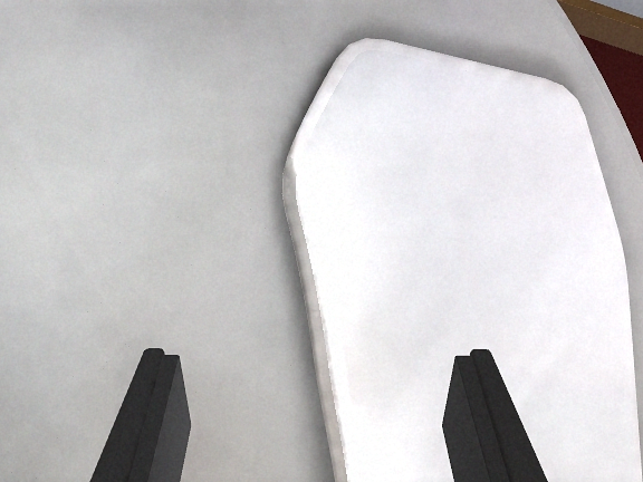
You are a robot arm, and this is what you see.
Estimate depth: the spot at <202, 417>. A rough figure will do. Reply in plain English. I'd say 0.26 metres.
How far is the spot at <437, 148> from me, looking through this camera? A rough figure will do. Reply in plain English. It's 0.24 metres away.
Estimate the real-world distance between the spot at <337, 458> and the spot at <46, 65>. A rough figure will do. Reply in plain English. Estimated: 0.20 metres.
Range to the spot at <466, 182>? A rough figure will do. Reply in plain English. Approximately 0.24 metres.
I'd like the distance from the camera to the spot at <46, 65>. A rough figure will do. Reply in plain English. I'd estimate 0.23 metres.
